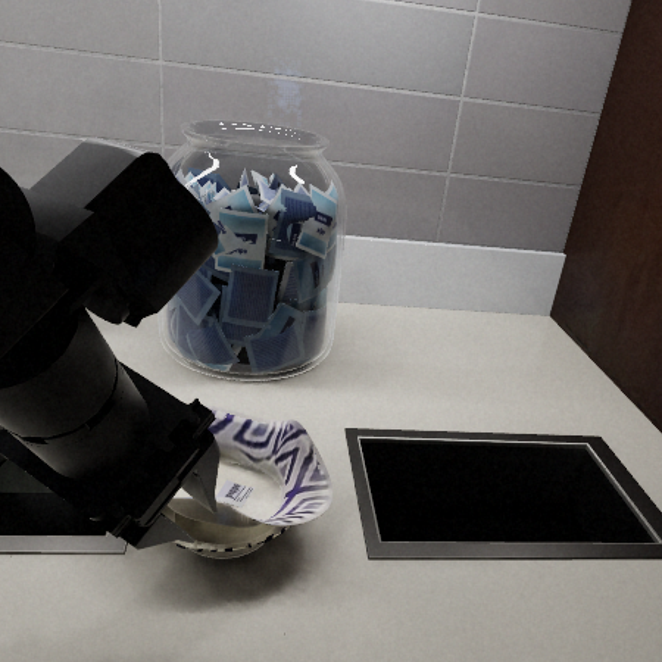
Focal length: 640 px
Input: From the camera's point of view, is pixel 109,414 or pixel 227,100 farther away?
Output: Looks like pixel 227,100.
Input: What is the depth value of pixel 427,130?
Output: It's 908mm away.
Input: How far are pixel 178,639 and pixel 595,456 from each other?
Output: Around 457mm, point to point.
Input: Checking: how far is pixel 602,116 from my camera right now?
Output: About 913mm.
